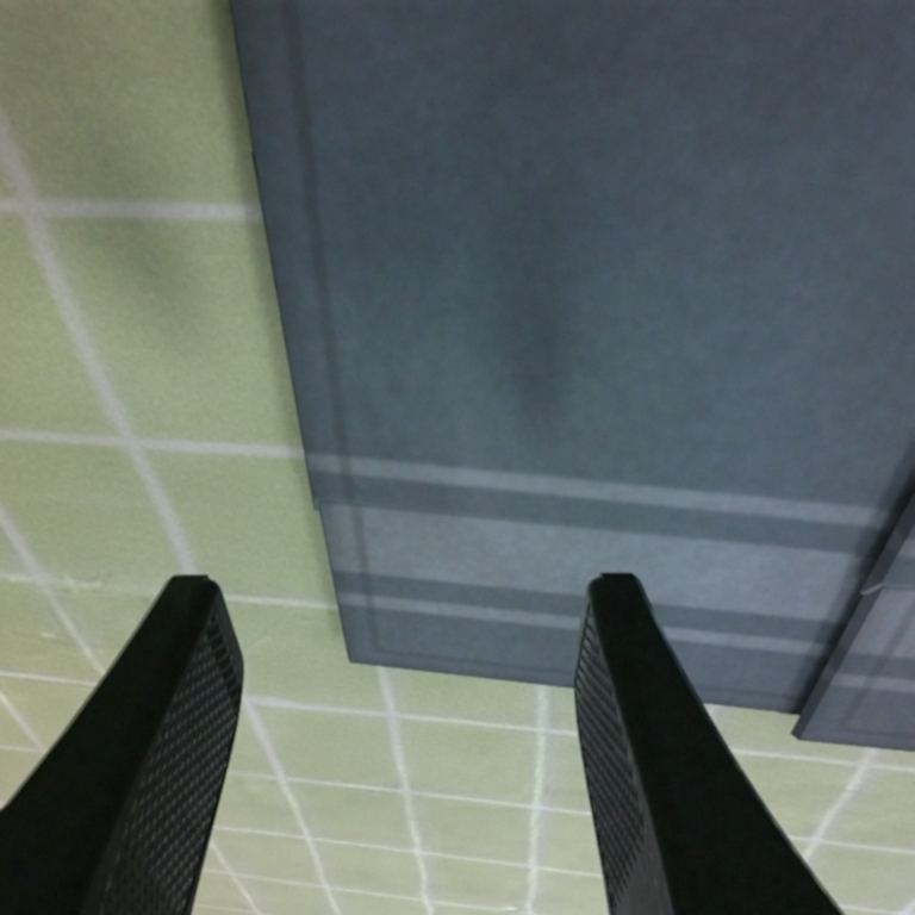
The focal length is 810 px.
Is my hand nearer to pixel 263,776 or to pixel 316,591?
pixel 316,591

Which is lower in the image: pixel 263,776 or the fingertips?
pixel 263,776

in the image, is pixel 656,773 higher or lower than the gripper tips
lower

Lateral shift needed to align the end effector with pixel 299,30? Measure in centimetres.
left: 1.1 cm

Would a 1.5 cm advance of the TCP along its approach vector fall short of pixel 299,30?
yes

